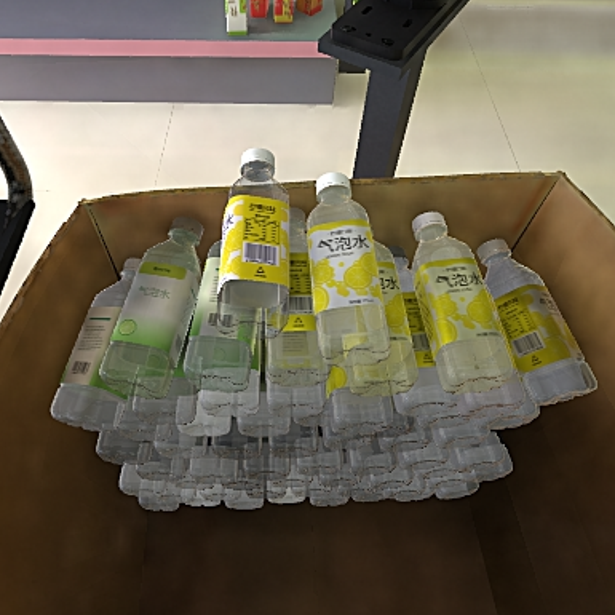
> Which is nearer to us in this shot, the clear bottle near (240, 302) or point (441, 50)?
the clear bottle near (240, 302)
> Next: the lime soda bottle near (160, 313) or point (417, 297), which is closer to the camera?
the lime soda bottle near (160, 313)
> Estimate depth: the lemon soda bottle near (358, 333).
0.371 metres
